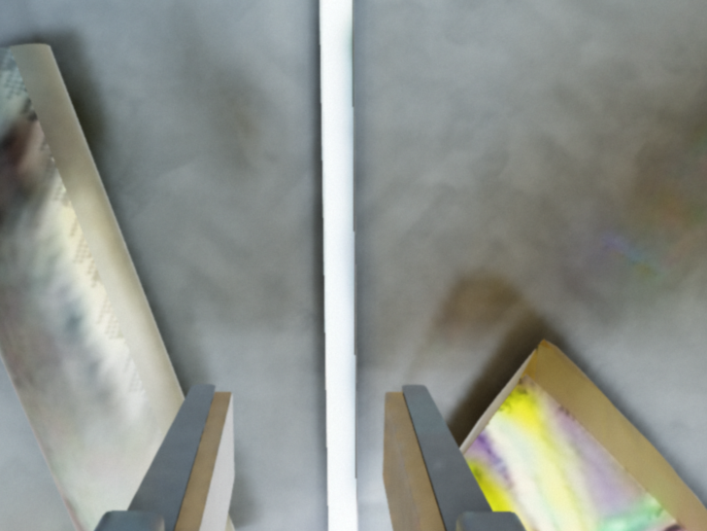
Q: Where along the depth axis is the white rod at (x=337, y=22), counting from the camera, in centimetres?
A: 17
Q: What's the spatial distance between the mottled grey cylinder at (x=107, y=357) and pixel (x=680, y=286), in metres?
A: 0.14
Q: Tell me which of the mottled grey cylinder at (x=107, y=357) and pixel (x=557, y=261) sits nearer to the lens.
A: mottled grey cylinder at (x=107, y=357)
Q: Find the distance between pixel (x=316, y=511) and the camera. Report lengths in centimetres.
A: 21
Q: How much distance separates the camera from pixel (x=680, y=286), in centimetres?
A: 20
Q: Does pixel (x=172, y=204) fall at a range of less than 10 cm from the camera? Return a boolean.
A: False
